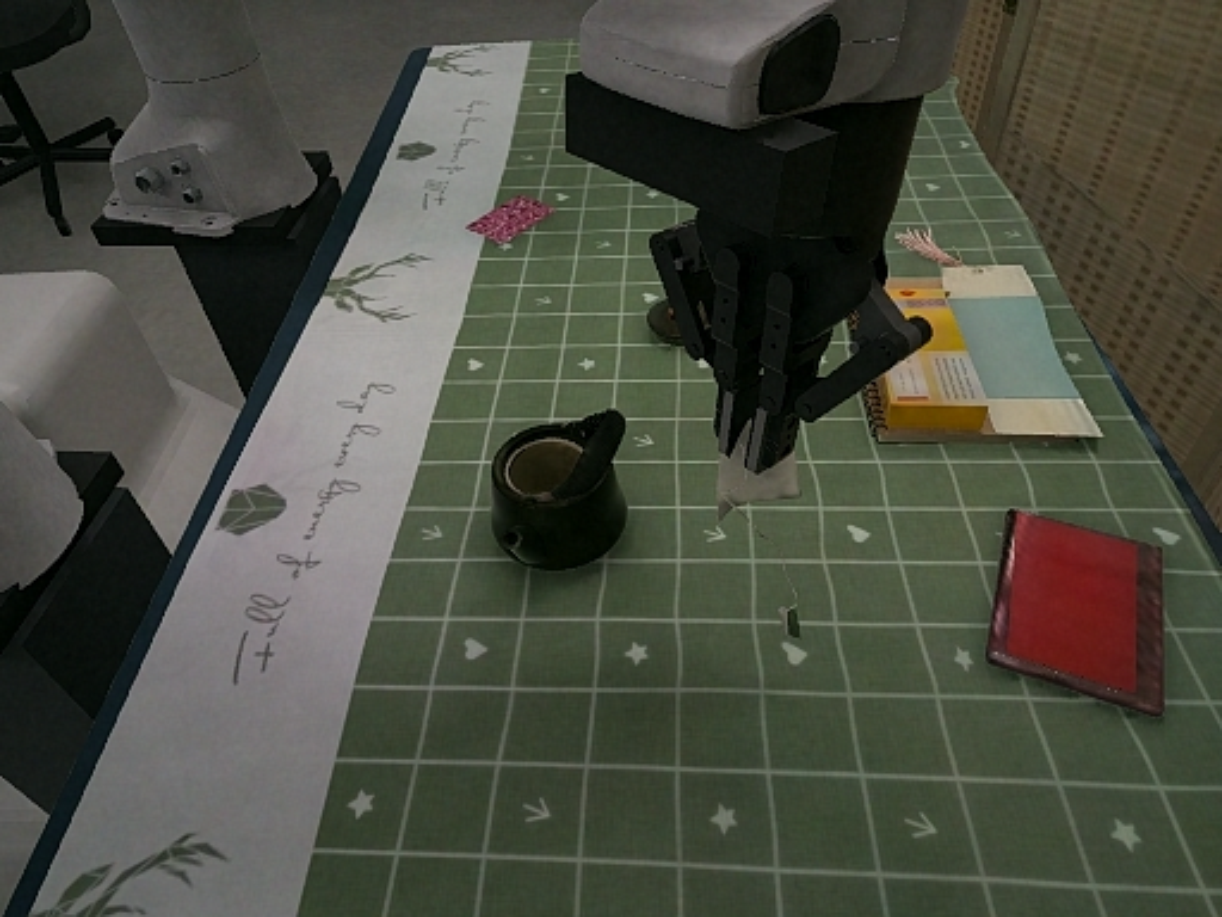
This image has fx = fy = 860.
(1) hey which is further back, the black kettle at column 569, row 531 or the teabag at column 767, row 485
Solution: The black kettle, it's more distant.
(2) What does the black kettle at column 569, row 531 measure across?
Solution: Probably around 8.6 cm.
